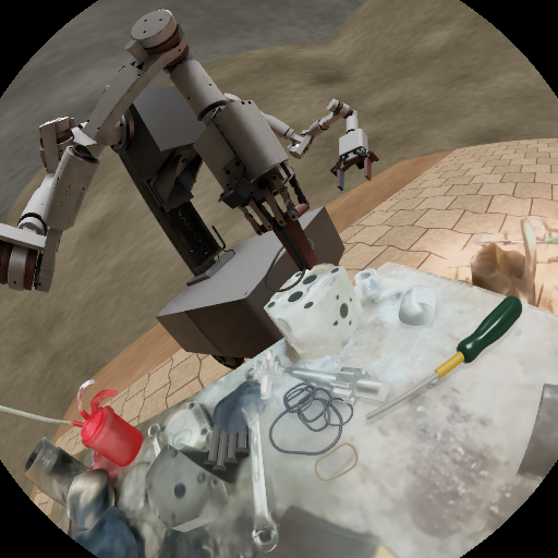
The range from the camera to the small dark blue rag at (240, 412) is 24.5 cm.
The distance of the silver metal pump housing at (311, 323) from the green handled screwdriver at (464, 351) is about 17.6 cm.
The distance between the lens and the long steel gear shaft at (347, 390) is 21.0 cm.
